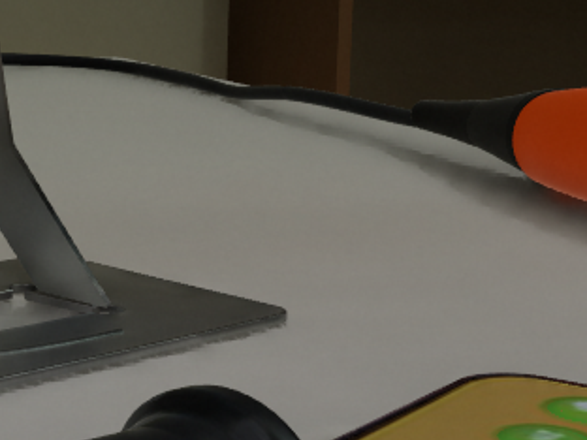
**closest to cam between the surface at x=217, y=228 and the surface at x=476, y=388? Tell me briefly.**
I'd say the surface at x=476, y=388.

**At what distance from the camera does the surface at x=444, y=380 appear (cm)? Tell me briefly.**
Approximately 19.8 centimeters.

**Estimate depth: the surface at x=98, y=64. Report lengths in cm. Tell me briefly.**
Somewhere near 58.7 centimeters.

